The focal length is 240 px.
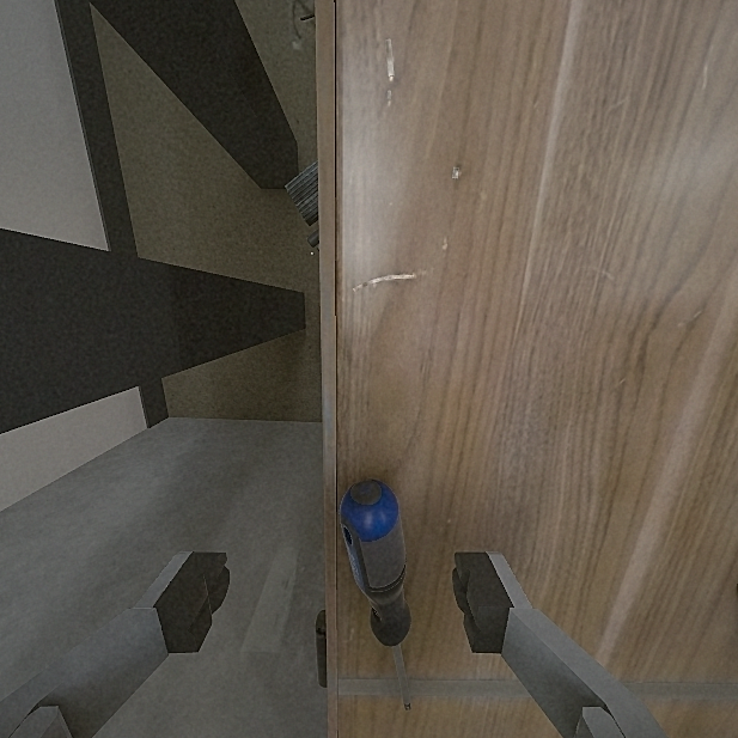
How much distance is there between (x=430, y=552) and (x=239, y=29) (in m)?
0.884

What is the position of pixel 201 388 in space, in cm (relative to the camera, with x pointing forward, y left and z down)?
(105.5, 73.7, 8.5)

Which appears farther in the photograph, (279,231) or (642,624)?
(279,231)

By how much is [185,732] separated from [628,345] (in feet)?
2.053

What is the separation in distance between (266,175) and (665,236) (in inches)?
38.87

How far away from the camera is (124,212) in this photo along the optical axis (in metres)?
0.864

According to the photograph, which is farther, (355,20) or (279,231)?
(279,231)

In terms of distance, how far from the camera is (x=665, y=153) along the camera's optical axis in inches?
4.39

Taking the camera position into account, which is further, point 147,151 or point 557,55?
point 147,151

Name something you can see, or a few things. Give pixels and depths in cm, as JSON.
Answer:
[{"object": "screwdriver", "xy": [369, 500], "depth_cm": 12.8}]

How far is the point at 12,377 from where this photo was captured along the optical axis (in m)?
0.173

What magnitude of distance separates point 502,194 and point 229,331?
0.460 m

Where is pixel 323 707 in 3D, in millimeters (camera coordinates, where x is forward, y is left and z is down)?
(334, 62, 458)

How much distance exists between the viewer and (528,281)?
12.5 centimetres

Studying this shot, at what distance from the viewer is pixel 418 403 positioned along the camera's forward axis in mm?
142

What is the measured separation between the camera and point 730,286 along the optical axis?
0.126 metres

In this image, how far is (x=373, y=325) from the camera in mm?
131

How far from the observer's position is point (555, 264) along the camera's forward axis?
0.123 metres
